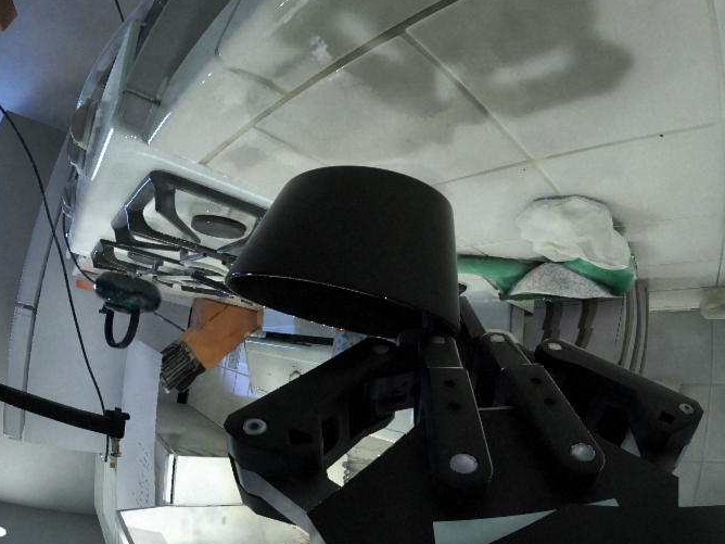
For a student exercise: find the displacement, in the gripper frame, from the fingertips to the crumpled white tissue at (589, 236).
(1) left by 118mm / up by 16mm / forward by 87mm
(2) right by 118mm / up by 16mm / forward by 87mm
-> 2
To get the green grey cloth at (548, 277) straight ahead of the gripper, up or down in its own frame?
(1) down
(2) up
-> 1
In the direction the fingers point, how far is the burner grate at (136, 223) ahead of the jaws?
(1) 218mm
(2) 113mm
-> 1
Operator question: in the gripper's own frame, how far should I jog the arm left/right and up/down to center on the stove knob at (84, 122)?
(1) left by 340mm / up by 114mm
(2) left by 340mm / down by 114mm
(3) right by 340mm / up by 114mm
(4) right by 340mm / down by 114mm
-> 1
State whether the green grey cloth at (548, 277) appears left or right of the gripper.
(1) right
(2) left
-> 1
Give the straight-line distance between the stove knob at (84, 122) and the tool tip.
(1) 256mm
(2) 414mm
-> 2
